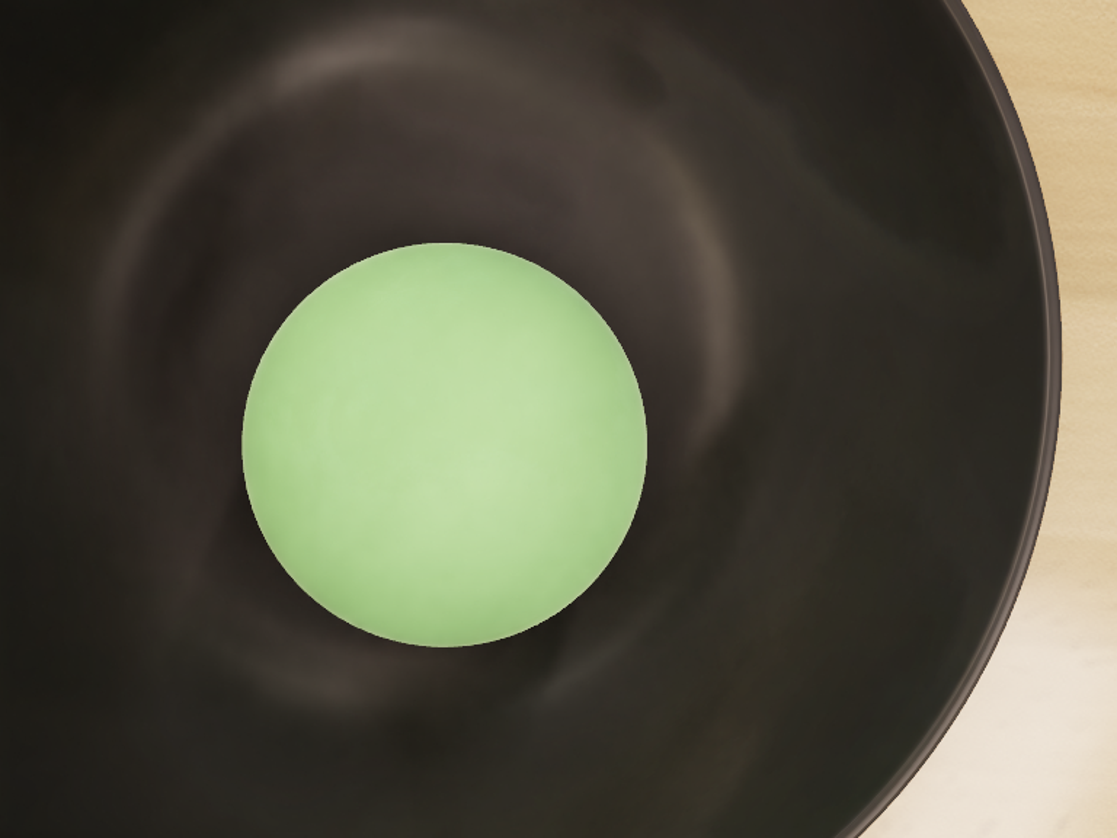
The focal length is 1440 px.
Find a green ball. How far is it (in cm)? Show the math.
Pixel: (463, 524)
Edges: (243, 445), (647, 445)
Size in the image = 647 − 243 = 404 px
Actual size ≈ 5.7 cm
Depth = focal length × actual size ÷ size in the image = 1440 × 5.7 ÷ 404 = 20.3 cm
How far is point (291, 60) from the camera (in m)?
0.236
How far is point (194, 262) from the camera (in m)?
0.238
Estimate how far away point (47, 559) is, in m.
0.222
